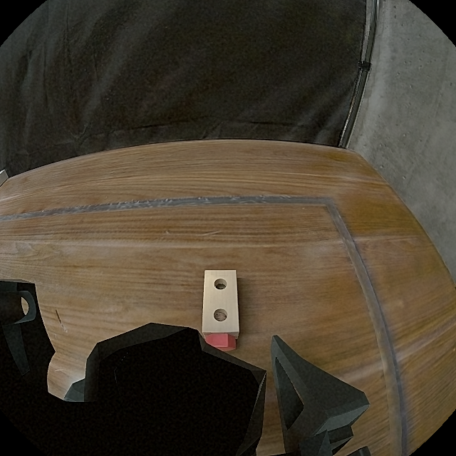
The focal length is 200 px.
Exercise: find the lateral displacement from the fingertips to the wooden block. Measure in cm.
Approximately 0.2 centimeters right.
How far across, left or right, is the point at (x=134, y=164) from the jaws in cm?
For the point at (x=134, y=164): 20.4 centimeters left.
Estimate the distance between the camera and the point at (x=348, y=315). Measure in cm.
Roughly 17.7 centimeters.
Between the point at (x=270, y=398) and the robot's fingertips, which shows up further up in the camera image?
The robot's fingertips are further up in the camera image.
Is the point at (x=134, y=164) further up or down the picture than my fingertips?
In the picture, the point at (x=134, y=164) appears further up.
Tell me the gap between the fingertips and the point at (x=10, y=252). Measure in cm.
About 42.7 centimeters.
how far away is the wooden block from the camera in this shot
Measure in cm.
It's 16.8 centimeters away.
